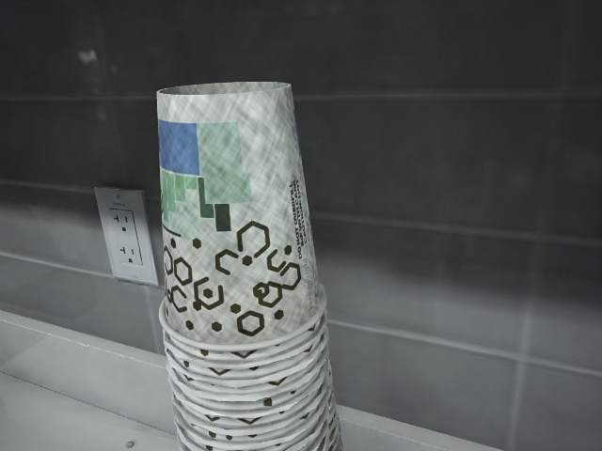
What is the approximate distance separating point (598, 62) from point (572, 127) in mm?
42

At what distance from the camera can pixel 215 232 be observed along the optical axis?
20.4cm

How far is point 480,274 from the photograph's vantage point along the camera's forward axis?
0.382m

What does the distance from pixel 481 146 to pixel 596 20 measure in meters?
0.101

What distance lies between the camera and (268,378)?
224mm

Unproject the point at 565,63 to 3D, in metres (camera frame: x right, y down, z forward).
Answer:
(0.172, -0.105, 0.309)

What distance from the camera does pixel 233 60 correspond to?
41.1cm

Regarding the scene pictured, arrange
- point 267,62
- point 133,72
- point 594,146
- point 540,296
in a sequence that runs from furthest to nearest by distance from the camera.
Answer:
1. point 133,72
2. point 267,62
3. point 540,296
4. point 594,146

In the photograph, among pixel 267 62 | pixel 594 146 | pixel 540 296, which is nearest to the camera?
pixel 594 146

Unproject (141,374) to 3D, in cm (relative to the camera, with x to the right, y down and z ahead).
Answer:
(-19.8, 18.5, 59.2)

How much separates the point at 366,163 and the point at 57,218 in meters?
0.406

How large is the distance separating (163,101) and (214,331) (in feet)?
0.340

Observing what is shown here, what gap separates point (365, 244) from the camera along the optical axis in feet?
1.369

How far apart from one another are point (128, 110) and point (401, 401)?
394 millimetres

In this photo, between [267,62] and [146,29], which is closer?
[267,62]

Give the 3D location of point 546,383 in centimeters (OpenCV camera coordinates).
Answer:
(20.0, 13.0, 39.0)

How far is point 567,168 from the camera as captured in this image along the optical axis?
12.98 inches

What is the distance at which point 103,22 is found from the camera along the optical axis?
456mm

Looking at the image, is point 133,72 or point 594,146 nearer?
point 594,146

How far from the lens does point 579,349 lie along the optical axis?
14.51 inches

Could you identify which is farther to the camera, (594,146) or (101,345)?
(101,345)

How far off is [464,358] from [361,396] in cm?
11.7

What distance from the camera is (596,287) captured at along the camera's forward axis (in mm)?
348
